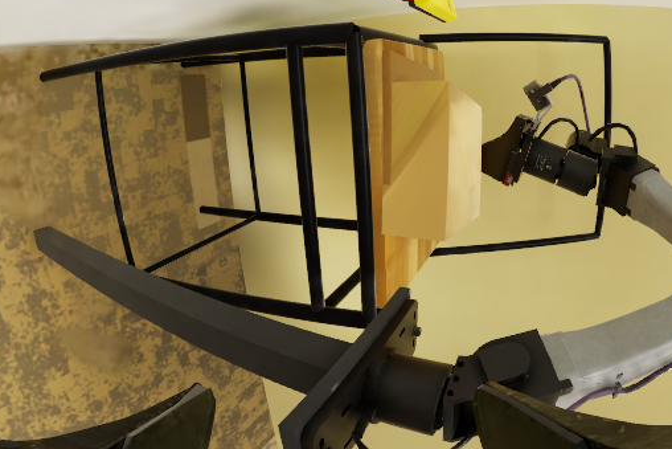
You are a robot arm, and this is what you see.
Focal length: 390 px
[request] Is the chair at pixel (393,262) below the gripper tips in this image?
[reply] No.
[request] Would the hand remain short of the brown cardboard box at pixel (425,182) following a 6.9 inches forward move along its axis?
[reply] yes
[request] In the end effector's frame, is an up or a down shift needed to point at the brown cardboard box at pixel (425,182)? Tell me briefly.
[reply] Go down.
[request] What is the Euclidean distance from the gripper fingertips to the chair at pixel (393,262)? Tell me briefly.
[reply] About 14.4 inches straight-line.
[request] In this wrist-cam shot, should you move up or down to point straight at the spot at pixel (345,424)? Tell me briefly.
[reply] Should be down.
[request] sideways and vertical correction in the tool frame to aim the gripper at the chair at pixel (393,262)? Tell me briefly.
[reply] Go 2.9 inches to the right and 7.6 inches down.
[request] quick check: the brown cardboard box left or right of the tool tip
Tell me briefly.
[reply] Pretty sure it's right.
